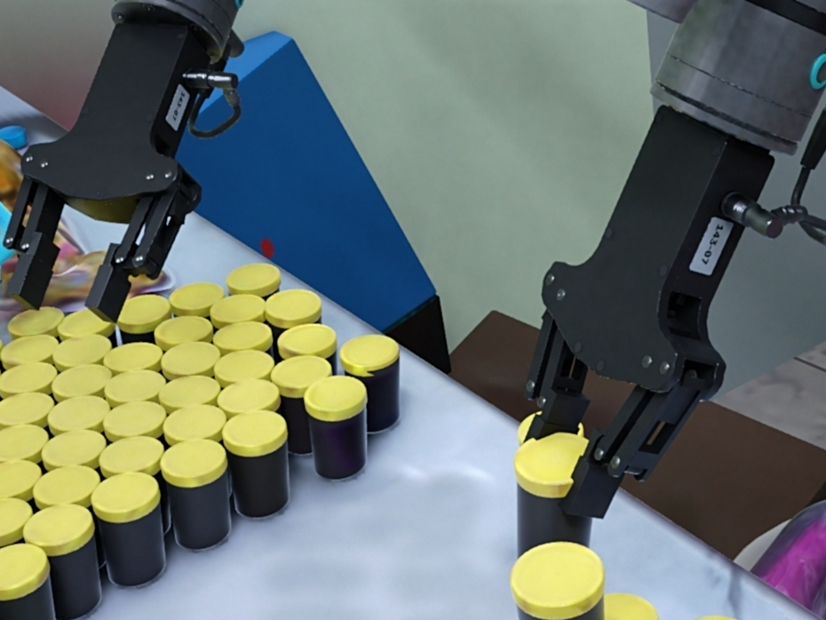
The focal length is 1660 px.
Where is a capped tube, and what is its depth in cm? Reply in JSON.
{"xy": [124, 525], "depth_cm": 79.3}
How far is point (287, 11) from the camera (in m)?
1.619
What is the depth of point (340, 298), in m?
1.574
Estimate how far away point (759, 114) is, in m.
0.560
